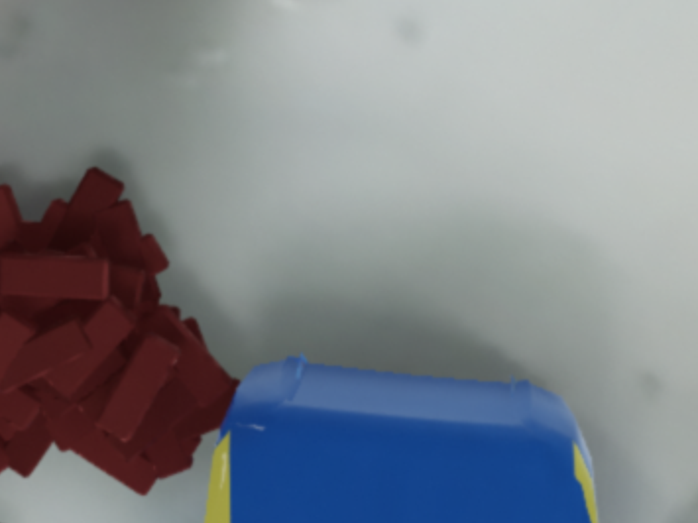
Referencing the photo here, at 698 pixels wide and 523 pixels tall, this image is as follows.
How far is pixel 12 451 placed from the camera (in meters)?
0.19

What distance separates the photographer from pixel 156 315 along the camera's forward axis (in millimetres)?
180

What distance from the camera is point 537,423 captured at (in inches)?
6.61

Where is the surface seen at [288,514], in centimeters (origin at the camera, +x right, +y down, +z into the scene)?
(-0.7, 3.0, 16.6)

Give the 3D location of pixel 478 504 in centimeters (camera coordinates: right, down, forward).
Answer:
(1.5, 2.8, 16.4)

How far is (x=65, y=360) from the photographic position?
0.18 metres

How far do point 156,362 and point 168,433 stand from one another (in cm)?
1.2

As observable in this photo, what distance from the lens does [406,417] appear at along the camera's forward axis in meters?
0.17

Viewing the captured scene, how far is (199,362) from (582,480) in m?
0.05

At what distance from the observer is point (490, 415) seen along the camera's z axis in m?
0.17

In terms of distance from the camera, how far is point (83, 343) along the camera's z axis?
0.18m

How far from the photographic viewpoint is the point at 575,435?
169 millimetres

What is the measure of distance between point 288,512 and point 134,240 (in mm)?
41

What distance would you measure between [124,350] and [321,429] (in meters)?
0.03

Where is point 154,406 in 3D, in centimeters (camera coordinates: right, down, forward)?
(-2.5, 1.9, 18.2)

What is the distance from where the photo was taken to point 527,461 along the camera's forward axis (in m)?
0.16

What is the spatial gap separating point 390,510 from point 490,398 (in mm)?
22

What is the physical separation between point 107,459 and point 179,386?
15mm
